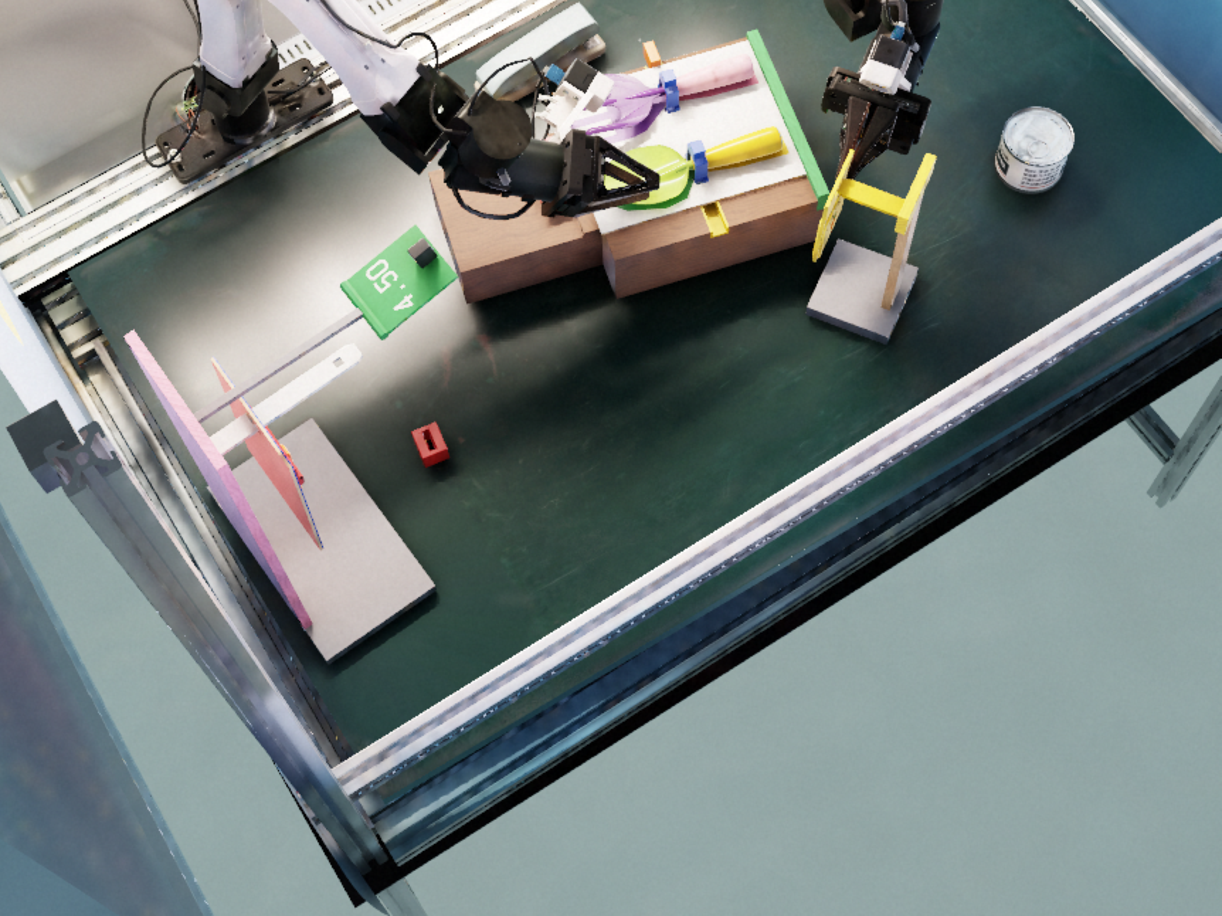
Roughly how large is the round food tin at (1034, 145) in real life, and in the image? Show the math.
Real size ≈ 9.3 cm
Edges: (1021, 192), (1046, 108)
Apparent size = √((1046 − 1021)² + (192 − 108)²) = 88 px
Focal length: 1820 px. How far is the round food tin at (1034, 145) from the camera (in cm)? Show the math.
Depth = focal length × real size ÷ apparent size = 1820 × 9.3 ÷ 88 = 192.3 cm
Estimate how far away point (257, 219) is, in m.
2.03
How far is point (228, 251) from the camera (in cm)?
201.3
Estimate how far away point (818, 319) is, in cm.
191.9
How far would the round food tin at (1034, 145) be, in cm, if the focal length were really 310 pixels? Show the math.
Depth = focal length × real size ÷ apparent size = 310 × 9.3 ÷ 88 = 32.8 cm
